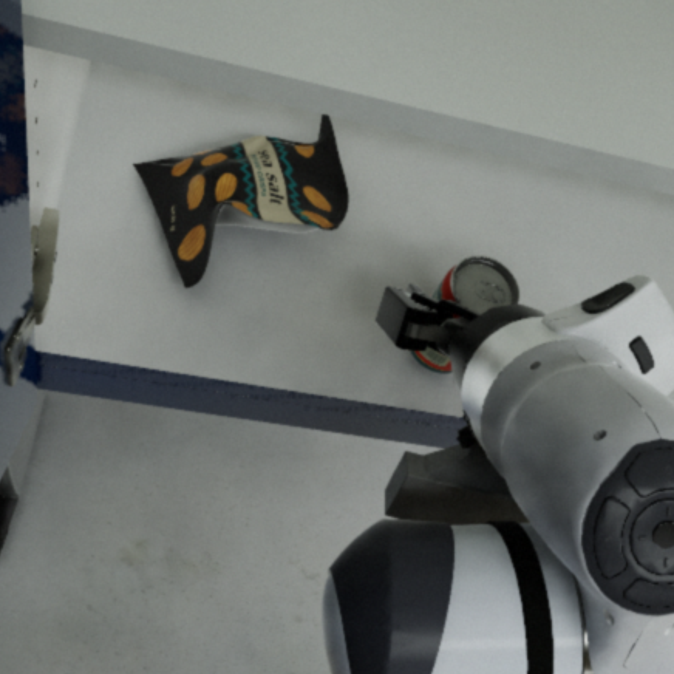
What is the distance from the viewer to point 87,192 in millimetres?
735

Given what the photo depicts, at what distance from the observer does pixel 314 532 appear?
133.7cm

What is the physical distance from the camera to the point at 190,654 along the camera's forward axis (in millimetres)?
1225

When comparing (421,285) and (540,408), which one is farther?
(421,285)

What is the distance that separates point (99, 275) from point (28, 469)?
65.0 cm

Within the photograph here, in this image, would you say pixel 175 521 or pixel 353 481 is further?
pixel 353 481

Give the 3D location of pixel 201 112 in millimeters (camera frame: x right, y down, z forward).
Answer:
(-115, -192, 797)

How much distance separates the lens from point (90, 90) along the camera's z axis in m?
0.776

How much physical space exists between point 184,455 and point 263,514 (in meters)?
0.140

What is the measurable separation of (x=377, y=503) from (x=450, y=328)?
826 mm

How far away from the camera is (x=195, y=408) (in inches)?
29.62

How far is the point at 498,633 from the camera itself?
417 millimetres

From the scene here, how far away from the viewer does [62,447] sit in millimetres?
1295

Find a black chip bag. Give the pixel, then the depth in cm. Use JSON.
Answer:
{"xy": [245, 197], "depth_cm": 70.9}

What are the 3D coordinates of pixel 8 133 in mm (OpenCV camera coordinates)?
(-142, -88, 407)

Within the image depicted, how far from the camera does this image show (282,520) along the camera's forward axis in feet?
4.370

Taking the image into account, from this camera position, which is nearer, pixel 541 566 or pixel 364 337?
pixel 541 566

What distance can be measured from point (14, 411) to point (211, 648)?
2.235 feet
